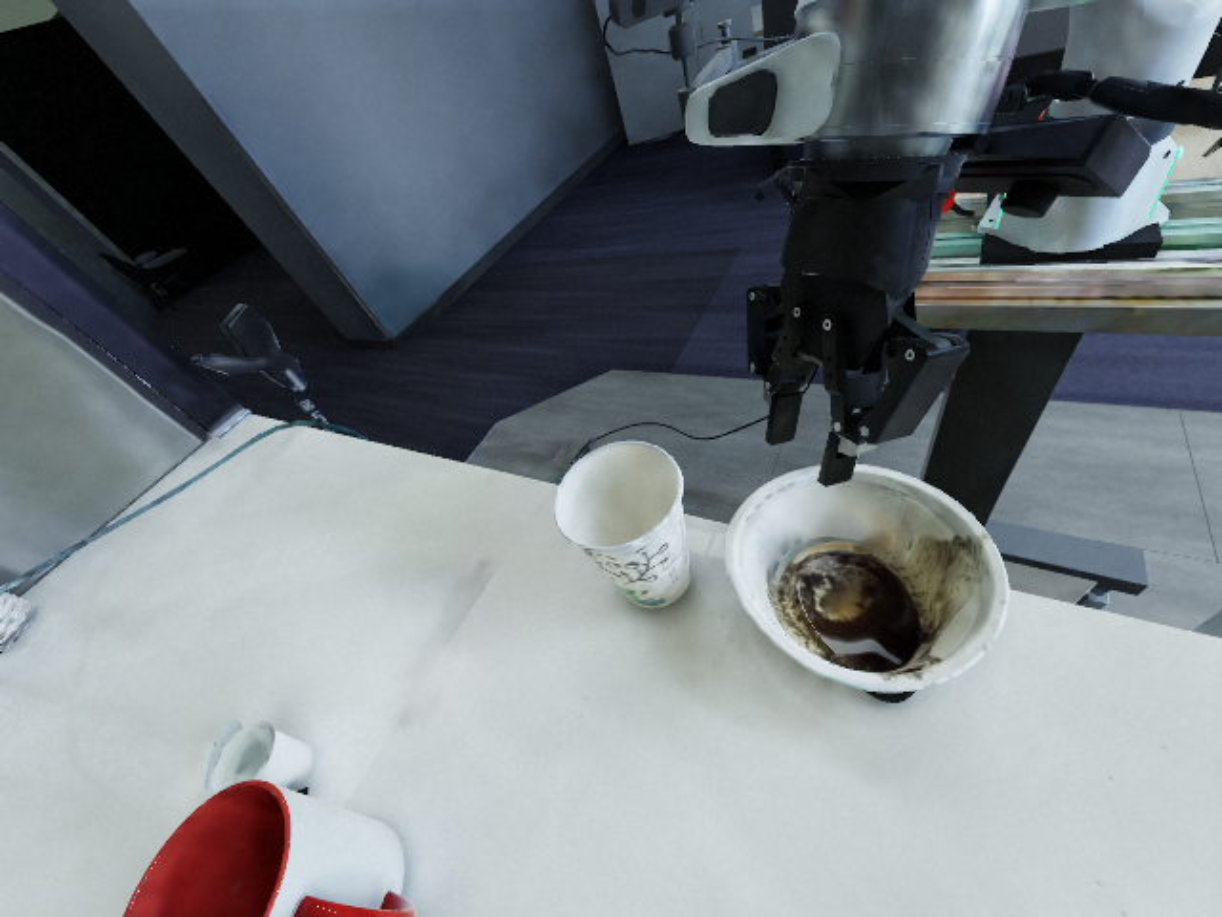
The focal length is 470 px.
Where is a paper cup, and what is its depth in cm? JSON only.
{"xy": [634, 478], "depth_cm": 35.5}
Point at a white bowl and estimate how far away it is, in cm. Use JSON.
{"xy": [904, 589], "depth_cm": 31.8}
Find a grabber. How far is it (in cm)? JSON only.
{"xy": [256, 331], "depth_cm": 75.2}
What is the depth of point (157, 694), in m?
0.46
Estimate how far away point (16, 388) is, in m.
0.63
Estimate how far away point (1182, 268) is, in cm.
54.2
